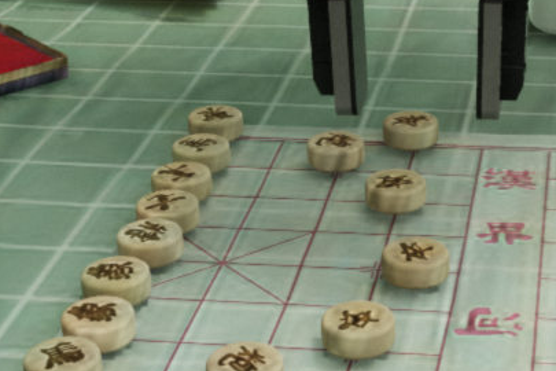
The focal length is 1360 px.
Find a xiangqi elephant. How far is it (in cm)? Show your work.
Location: (91, 316)
Edges: (61, 330), (135, 320)
Apparent size = √((135 - 61)² + (330 - 320)²) = 75 px
Real size ≈ 2.5 cm
Depth = focal length × real size / apparent size = 1360 × 2.5 / 75 = 45.3 cm
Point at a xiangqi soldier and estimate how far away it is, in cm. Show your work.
Location: (367, 333)
Edges: (321, 330), (395, 330)
Apparent size = 395 - 321 = 74 px
Real size ≈ 2.5 cm
Depth = focal length × real size / apparent size = 1360 × 2.5 / 74 = 45.9 cm
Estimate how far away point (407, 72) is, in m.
0.70
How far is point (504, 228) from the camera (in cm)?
54.3
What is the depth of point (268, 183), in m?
0.59
